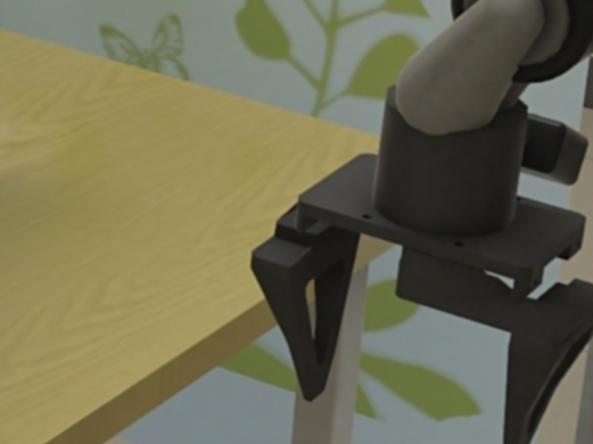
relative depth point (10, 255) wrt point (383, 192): 47 cm.
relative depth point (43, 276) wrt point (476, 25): 52 cm.
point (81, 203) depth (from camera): 155 cm.
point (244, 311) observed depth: 143 cm.
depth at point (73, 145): 163 cm.
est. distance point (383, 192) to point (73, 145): 66 cm.
